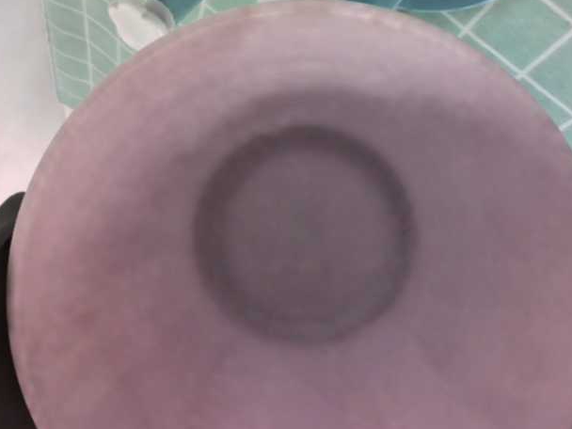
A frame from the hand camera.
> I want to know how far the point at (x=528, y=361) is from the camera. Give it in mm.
95 millimeters.
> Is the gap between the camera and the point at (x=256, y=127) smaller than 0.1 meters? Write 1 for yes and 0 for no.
0
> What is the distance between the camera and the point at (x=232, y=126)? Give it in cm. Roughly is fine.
14 centimeters.
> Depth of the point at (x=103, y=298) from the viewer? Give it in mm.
106 millimeters.
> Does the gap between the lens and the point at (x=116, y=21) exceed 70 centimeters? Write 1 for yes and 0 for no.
0
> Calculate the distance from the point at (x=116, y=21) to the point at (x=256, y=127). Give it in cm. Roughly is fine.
16 centimeters.
